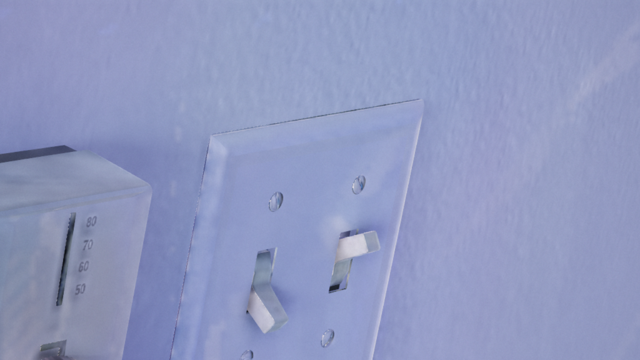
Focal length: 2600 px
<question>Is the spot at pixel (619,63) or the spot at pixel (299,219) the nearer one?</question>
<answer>The spot at pixel (299,219).</answer>
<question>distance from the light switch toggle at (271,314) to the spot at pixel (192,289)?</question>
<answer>About 3 cm.</answer>
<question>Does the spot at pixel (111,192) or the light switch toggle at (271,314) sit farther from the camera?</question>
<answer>The light switch toggle at (271,314).</answer>
